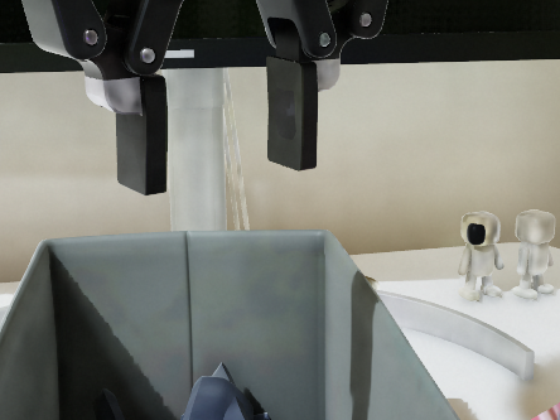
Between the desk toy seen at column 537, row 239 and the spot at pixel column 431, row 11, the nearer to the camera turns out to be the spot at pixel column 431, row 11.
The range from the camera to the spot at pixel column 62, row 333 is 51 centimetres.
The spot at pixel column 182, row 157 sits 79 centimetres from the camera.
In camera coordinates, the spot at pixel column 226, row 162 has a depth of 85 centimetres.
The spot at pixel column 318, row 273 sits 51 centimetres from the camera.
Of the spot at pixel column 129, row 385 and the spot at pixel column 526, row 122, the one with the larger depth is the spot at pixel column 526, row 122.
